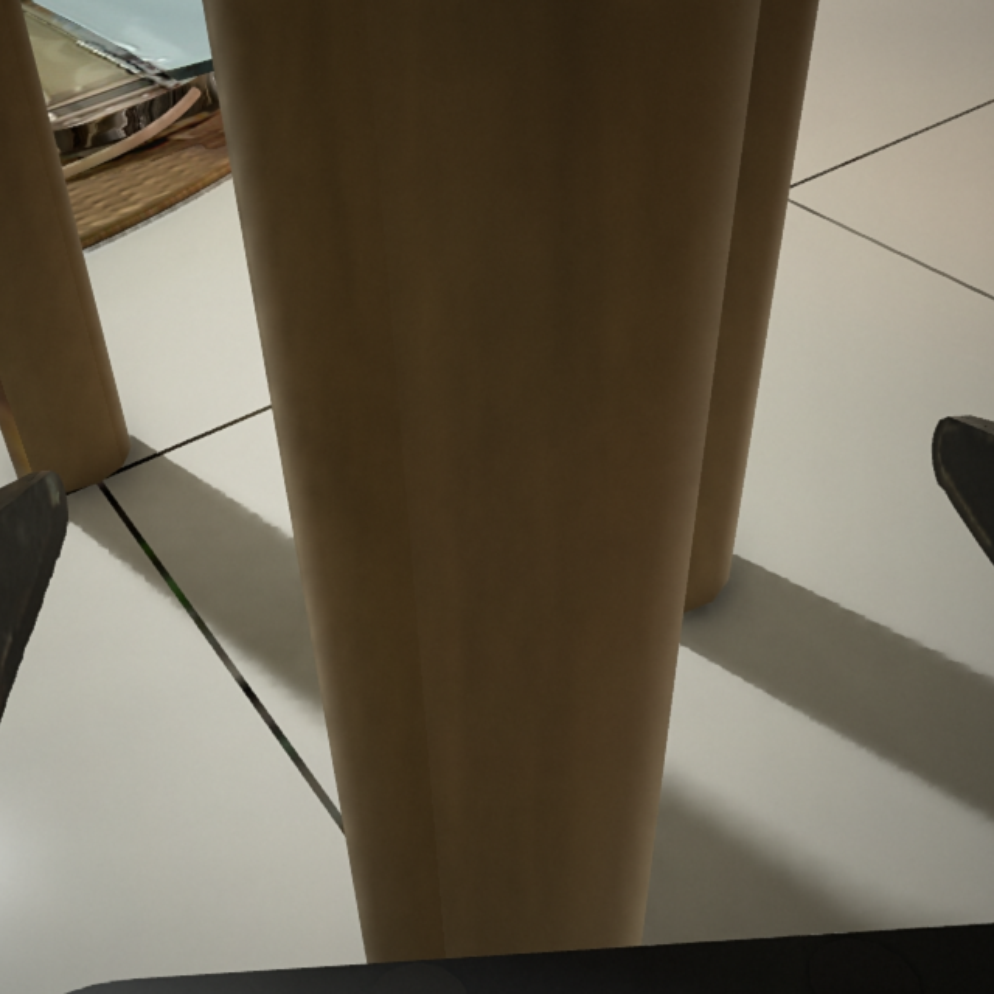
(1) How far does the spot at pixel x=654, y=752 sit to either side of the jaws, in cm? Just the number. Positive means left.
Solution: -2.8
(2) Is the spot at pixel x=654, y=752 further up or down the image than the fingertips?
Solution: down
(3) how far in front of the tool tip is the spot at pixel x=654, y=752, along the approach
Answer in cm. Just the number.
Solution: 0.5
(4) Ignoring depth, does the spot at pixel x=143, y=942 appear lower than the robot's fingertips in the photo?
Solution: yes
